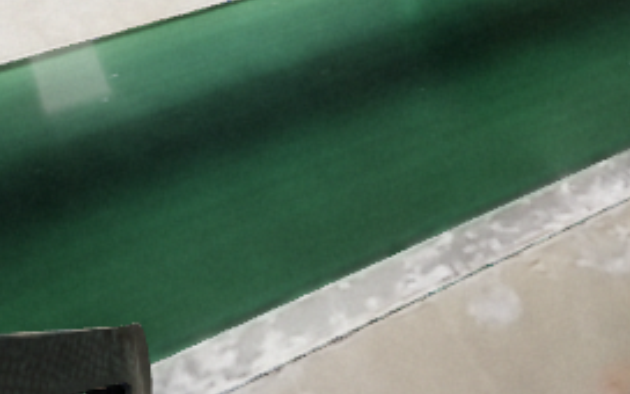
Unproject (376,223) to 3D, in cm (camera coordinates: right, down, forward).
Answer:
(4.9, 2.2, 42.4)

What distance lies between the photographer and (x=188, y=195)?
46.9cm

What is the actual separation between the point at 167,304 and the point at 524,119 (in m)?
0.322

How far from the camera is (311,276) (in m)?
0.401

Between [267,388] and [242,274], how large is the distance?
0.305 feet

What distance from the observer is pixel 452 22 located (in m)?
0.577

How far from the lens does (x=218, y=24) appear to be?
62.1 centimetres

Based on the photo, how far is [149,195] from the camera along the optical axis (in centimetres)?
47.5

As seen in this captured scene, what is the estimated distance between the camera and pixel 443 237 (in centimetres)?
39.6

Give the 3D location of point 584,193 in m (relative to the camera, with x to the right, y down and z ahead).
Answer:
(0.205, -0.002, 0.403)

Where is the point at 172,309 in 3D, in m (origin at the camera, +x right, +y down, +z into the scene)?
(-0.094, 0.080, 0.401)

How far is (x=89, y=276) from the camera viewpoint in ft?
1.411

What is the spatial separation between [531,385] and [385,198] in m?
0.182

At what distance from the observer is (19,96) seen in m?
0.580

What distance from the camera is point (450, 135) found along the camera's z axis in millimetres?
474

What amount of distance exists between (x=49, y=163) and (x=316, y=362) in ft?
0.980
